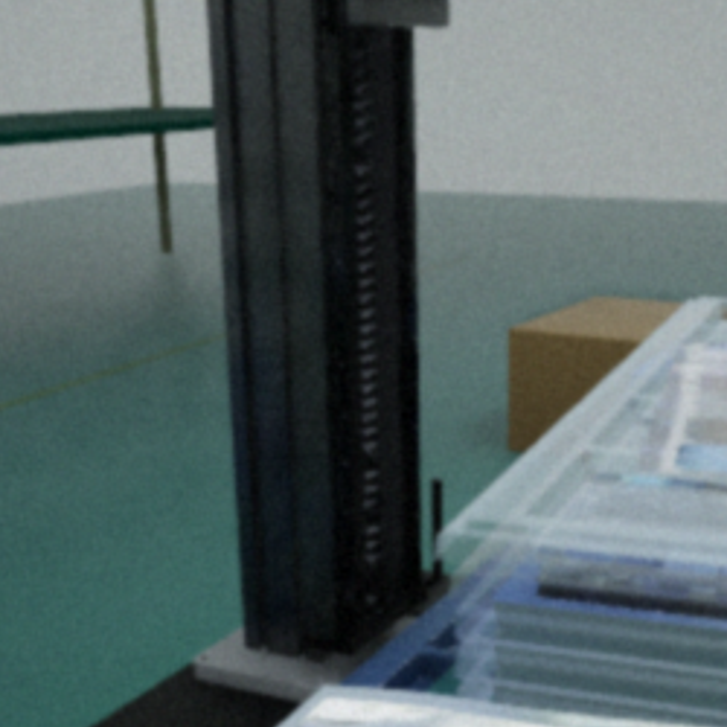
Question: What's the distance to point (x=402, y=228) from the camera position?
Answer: about 1.132 meters

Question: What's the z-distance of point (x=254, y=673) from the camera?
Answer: about 1.134 meters

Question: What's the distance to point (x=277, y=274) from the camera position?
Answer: about 1.090 meters

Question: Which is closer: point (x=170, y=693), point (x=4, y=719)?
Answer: point (x=170, y=693)

